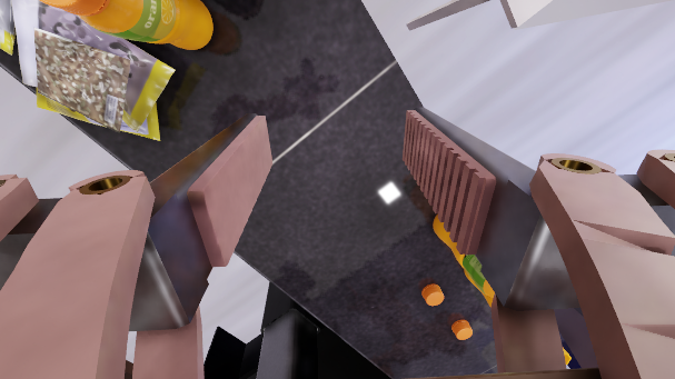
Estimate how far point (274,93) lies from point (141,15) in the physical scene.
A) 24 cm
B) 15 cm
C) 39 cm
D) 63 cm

B)

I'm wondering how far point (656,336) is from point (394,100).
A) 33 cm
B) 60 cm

A)

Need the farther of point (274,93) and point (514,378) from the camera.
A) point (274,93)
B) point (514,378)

A)

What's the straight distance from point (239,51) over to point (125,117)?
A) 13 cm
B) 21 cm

A)

